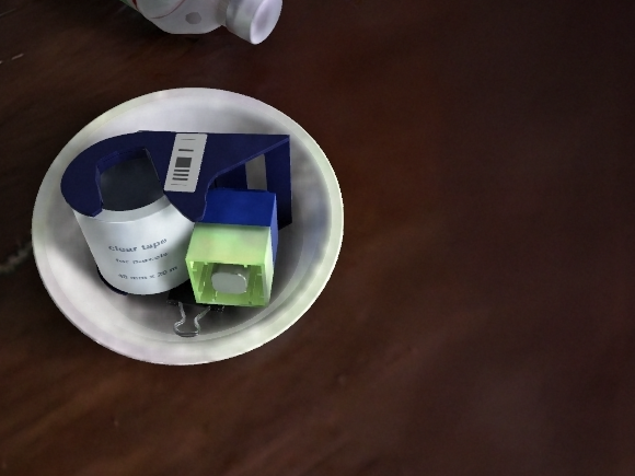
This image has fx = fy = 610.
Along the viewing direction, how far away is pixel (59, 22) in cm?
35.0
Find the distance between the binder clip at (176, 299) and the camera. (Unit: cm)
26.6
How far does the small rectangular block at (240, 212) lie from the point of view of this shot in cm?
25.4
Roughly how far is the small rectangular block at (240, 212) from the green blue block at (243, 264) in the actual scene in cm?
2.6
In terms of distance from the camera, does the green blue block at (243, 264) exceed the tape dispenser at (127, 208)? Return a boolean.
false
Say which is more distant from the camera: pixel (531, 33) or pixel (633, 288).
pixel (531, 33)
